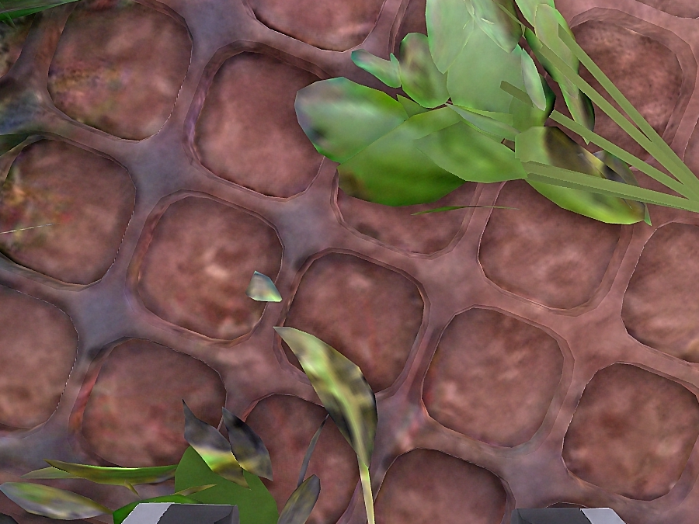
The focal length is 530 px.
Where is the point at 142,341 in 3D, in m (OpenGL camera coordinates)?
(-0.057, -0.022, -0.150)

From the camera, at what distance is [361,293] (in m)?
0.147

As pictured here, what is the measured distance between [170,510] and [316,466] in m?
0.075

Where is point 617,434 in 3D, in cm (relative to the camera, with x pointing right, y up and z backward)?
(7.5, -4.8, -14.7)

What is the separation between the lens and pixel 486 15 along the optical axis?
0.416 ft

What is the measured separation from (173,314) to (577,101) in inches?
4.82

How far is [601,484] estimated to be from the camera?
15.0 centimetres

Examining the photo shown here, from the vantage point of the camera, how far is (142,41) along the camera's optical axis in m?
0.145

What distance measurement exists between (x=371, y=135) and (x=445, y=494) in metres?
0.101

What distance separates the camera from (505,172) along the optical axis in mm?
130

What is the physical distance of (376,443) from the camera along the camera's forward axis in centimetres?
14.7

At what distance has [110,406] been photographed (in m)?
0.150

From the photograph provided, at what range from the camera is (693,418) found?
0.484ft

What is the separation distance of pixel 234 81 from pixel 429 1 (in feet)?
0.186

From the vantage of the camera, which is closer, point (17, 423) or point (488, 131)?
point (488, 131)

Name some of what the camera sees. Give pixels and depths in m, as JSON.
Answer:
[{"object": "green cutting", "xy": [424, 148], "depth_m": 0.130}, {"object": "long thin leaf", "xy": [348, 393], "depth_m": 0.142}]
